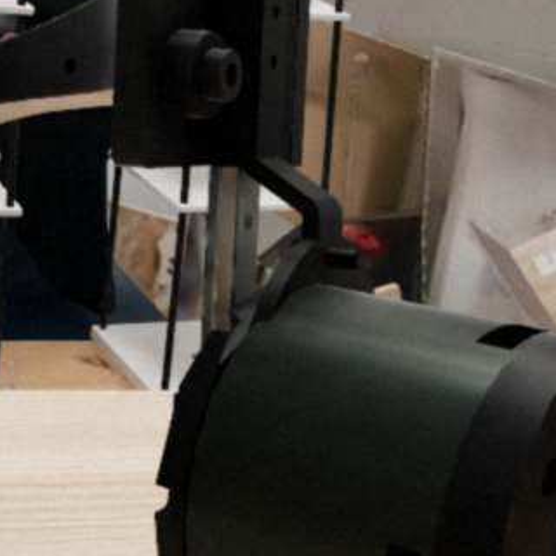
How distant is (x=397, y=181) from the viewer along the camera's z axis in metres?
2.259

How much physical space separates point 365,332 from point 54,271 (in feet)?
4.236

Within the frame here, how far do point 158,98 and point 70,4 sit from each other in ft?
3.634

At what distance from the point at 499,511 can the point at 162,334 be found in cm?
121.7

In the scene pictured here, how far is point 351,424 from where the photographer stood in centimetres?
23.1

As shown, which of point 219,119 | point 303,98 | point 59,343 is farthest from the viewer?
point 59,343

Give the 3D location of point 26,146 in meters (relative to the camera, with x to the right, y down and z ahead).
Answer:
(-0.228, -0.119, 1.501)

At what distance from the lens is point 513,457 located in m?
0.220

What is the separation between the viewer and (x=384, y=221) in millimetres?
2157

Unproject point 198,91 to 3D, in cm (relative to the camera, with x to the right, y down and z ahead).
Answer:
(-1.2, -2.9, 25.4)

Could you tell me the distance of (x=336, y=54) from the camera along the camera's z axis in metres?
1.331

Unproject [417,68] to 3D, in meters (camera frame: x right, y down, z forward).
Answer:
(0.184, -0.276, 2.204)

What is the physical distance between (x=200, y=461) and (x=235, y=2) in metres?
0.074

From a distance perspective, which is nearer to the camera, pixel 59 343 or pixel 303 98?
pixel 303 98

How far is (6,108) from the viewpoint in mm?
288

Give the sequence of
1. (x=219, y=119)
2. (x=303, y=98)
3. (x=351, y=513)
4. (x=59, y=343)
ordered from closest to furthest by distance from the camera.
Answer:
(x=351, y=513)
(x=219, y=119)
(x=303, y=98)
(x=59, y=343)

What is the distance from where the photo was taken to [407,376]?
0.233 meters

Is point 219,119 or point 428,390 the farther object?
point 219,119

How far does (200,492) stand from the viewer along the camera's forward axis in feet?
0.790

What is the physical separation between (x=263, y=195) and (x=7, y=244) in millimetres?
225

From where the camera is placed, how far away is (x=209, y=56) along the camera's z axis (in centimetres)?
25.5

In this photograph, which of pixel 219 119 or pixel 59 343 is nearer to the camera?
pixel 219 119

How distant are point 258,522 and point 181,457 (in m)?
0.015
